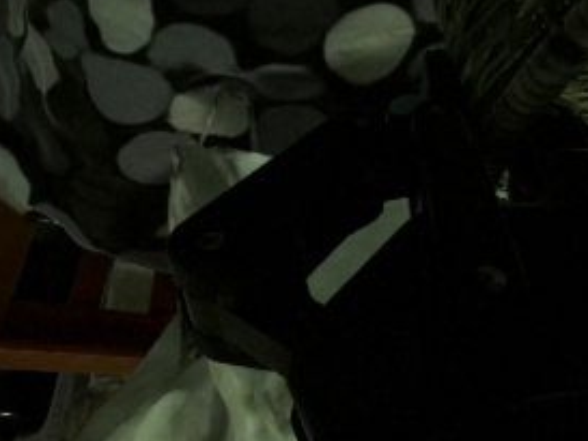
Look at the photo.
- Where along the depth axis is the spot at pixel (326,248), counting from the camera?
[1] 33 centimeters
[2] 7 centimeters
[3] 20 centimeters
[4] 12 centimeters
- [4] 12 centimeters
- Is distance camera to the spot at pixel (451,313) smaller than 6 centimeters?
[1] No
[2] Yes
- [1] No
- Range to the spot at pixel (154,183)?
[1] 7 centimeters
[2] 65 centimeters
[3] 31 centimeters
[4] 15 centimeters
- [2] 65 centimeters
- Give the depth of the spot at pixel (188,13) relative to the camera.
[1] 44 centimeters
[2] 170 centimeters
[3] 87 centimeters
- [1] 44 centimeters
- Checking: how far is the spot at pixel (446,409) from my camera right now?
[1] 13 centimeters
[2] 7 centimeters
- [2] 7 centimeters
